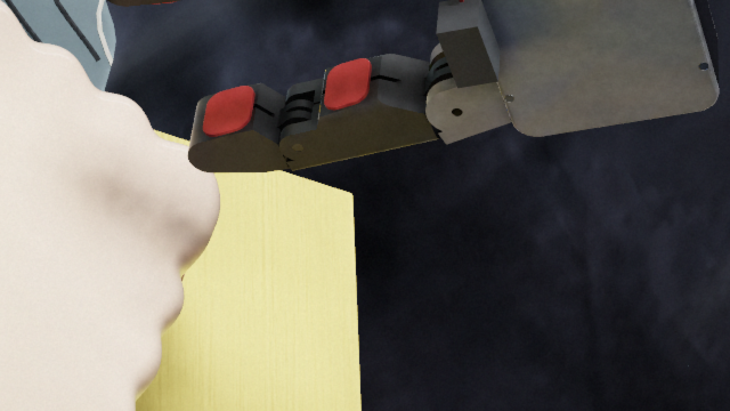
Query: What is the depth value of the spot at (459, 389), in feet? No need to be exact.
Result: Approx. 7 ft
Query: Which is the more faraway one, the spot at (484, 46) or the spot at (327, 354)?
Result: The spot at (327, 354)
Query: Which of these is closer to the viewer: the spot at (75, 336) or the spot at (406, 303)?
Result: The spot at (75, 336)
Query: i need the depth for the spot at (512, 66)
[feet] No need to be exact.
Result: Approx. 4 ft
Query: What's the range from the camera to the spot at (236, 156), in feet? No need to be exact.
Result: Approx. 4 ft
